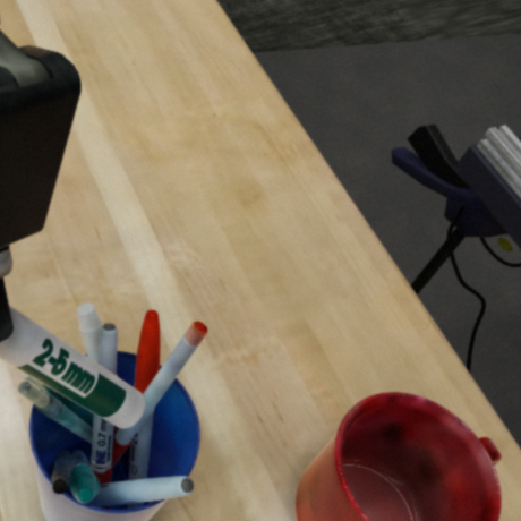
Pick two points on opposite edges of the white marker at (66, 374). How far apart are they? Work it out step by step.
Real span ≈ 1.7 cm
Edge pixels: (57, 391), (80, 352)
Span in the image = sqrt((80 - 57)^2 + (391 - 352)^2) = 45 px
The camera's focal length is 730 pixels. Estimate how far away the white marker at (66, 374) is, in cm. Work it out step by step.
Depth = focal length * real span / span in the image = 730 * 1.7 / 45 = 27.6 cm
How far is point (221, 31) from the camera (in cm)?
71.7
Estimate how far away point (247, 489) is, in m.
0.434
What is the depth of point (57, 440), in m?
0.408
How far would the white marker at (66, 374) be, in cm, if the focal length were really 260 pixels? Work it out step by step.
Depth = focal length * real span / span in the image = 260 * 1.7 / 45 = 9.8 cm
